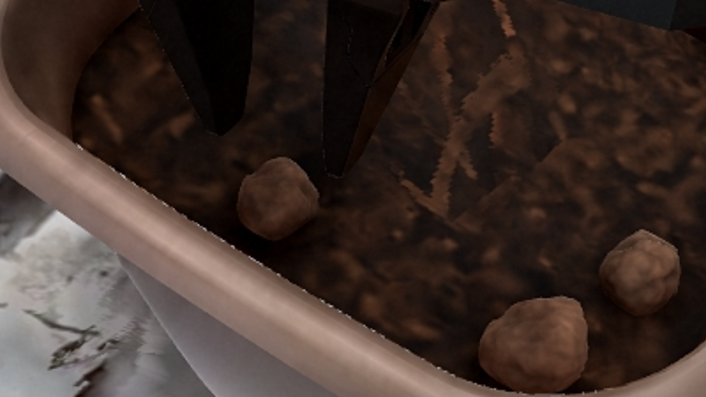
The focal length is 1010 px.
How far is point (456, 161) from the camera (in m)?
0.29
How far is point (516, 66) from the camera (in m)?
0.32
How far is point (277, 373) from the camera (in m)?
0.25
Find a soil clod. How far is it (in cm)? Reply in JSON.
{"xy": [263, 212], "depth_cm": 25.0}
